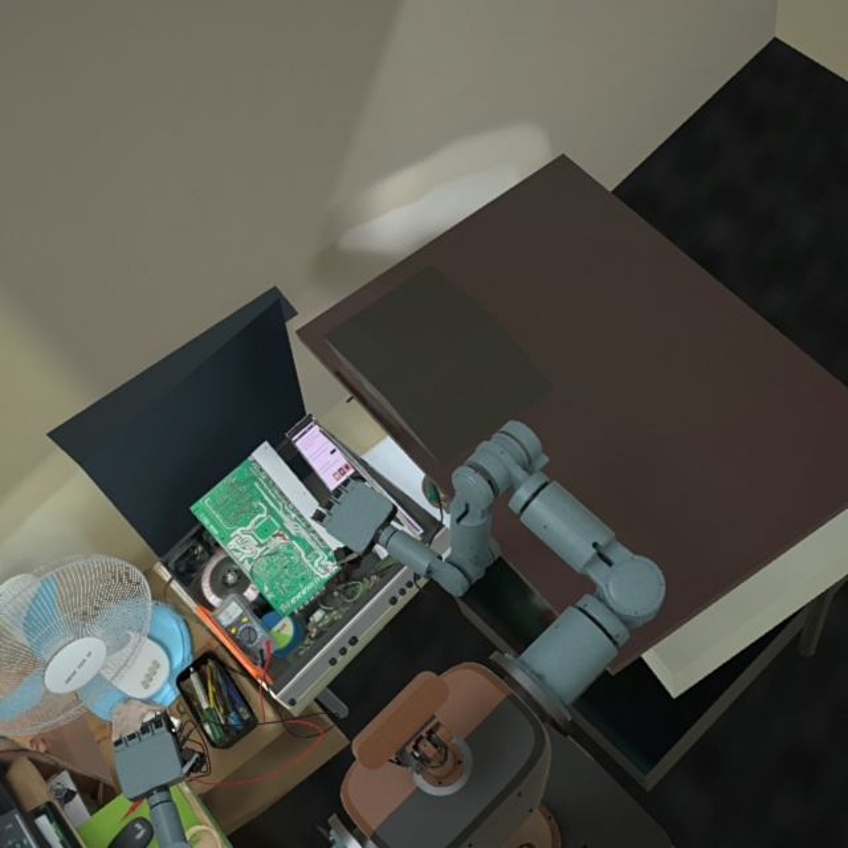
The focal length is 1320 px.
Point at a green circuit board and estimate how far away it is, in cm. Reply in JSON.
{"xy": [247, 508], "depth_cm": 262.6}
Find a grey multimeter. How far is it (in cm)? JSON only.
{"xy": [239, 630], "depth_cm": 257.0}
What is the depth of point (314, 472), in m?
2.76
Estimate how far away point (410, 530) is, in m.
2.62
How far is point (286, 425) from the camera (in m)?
2.76
